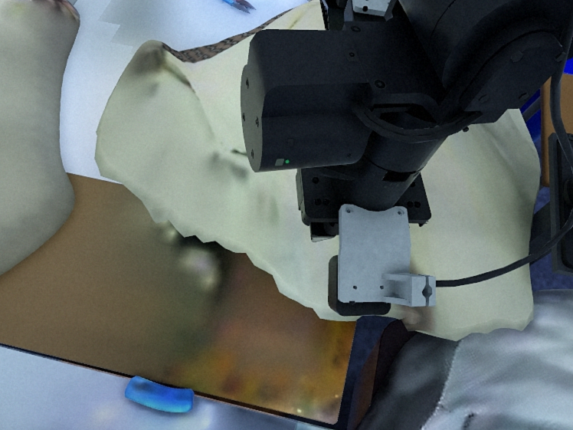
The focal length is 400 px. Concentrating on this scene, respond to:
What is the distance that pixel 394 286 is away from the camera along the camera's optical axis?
27.9 centimetres

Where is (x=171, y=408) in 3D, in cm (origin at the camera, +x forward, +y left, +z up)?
(41.6, 11.6, -19.5)

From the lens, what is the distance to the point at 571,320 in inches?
19.05

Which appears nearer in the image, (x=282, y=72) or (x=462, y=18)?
(x=462, y=18)

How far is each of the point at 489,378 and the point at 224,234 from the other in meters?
0.37

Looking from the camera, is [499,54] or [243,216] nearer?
[499,54]

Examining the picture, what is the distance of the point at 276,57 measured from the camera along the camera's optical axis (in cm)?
18.4

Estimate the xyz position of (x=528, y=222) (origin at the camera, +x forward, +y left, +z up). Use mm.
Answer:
(570, -357, -11)

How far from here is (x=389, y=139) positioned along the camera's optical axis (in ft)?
0.76

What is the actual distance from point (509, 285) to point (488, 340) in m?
0.08

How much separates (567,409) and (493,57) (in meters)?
0.45

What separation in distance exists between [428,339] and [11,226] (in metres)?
0.54

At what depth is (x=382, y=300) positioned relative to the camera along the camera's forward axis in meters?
0.28

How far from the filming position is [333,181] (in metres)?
0.30

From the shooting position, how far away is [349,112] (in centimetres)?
20.3

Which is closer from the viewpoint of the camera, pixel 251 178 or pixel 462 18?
pixel 462 18

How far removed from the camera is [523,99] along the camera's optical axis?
0.567 feet

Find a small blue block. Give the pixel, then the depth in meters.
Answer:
[148, 391], 0.424 meters
